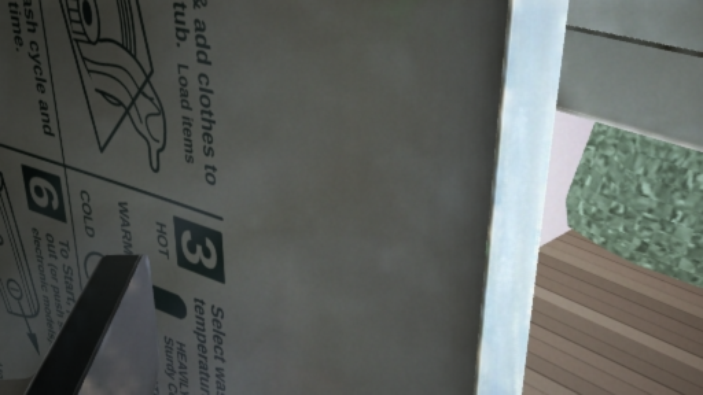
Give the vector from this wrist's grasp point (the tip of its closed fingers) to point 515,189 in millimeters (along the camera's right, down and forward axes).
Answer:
(19, -13, 23)

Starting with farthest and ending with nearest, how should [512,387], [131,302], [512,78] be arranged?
1. [512,387]
2. [512,78]
3. [131,302]

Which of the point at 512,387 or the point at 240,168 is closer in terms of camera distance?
the point at 512,387

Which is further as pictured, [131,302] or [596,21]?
[596,21]

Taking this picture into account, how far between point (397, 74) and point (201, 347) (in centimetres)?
12.4

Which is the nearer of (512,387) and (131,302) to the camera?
(131,302)

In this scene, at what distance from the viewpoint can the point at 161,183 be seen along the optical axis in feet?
0.81

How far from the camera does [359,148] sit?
19.9 centimetres

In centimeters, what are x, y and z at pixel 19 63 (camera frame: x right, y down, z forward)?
(-10.6, -4.3, 26.5)

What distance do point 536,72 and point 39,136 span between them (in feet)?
0.60

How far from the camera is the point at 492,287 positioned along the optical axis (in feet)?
0.55

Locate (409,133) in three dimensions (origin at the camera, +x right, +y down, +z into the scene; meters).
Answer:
(0.013, -0.014, 0.188)

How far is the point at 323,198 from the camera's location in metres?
0.21

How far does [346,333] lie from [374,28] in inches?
3.32

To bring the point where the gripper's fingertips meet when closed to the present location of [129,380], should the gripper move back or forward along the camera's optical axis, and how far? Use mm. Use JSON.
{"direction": "back", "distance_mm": 27}

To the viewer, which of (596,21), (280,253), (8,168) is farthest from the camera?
(596,21)

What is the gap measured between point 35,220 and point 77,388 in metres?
0.22

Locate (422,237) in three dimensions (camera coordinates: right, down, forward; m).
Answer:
(0.017, 0.010, 0.196)

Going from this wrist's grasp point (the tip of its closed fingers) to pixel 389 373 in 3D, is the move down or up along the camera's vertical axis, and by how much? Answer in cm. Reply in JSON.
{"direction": "down", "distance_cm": 3.5}

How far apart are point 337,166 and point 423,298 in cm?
3.9

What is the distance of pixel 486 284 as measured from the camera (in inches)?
6.56

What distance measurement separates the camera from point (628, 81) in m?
0.46

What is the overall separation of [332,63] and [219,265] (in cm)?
8.0

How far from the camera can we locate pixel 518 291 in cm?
17.4

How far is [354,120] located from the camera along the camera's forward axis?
19.6 cm

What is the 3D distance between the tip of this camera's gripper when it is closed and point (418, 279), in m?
0.06

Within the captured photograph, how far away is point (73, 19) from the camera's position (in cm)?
24.3
